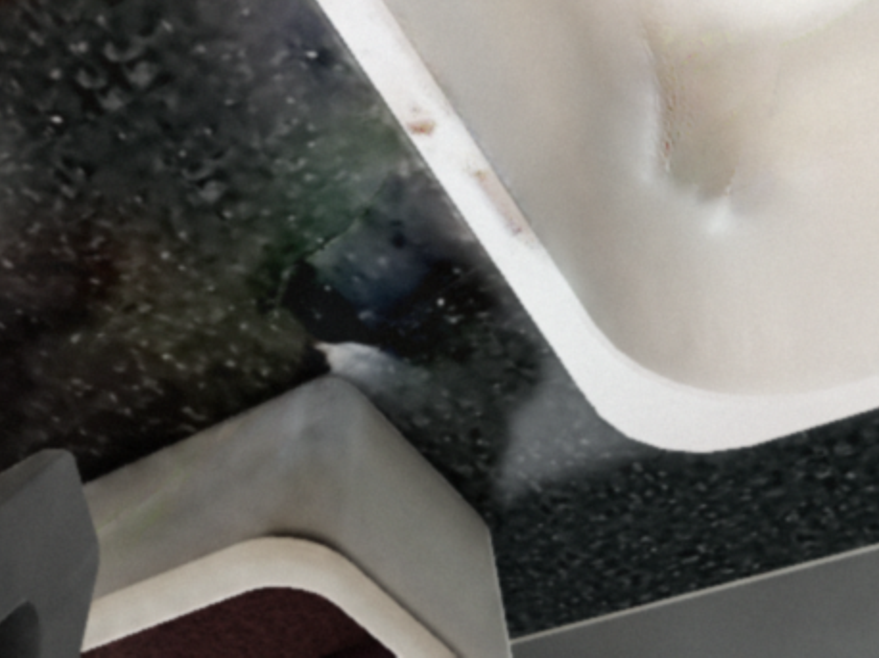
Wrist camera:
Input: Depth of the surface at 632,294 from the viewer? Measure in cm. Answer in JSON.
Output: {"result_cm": 46.8}
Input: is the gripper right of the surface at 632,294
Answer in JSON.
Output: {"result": false}
